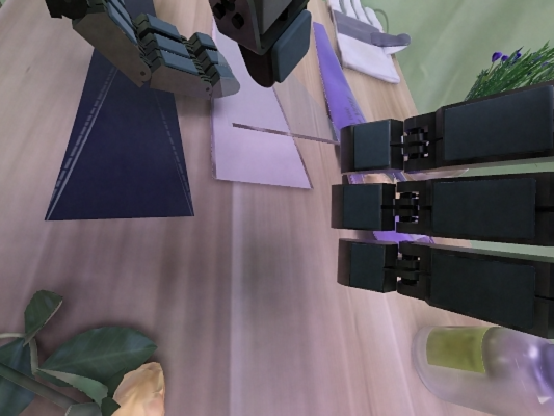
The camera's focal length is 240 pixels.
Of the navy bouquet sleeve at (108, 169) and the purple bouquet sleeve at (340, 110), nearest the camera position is the navy bouquet sleeve.
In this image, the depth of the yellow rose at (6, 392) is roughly 0.124 m.
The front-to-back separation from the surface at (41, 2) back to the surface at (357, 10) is 0.301 m.
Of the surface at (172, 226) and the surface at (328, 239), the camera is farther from the surface at (328, 239).
